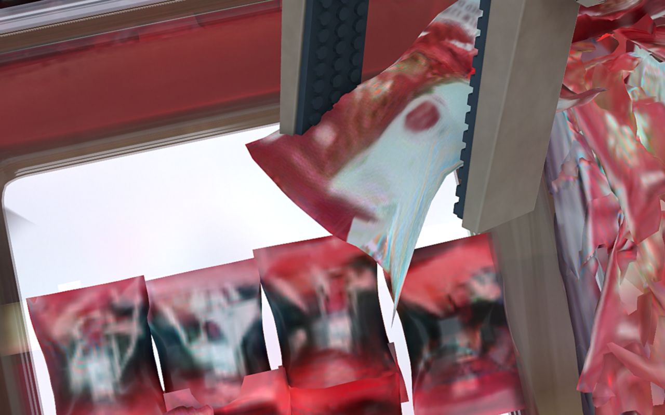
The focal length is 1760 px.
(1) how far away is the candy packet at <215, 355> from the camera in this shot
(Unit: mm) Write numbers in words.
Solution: five hundred ninety-seven millimetres
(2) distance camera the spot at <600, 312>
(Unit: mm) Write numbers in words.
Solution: four hundred sixty-two millimetres
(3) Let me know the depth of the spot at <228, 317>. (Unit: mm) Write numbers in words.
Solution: six hundred two millimetres
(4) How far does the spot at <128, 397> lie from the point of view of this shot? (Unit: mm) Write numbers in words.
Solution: five hundred ninety-five millimetres
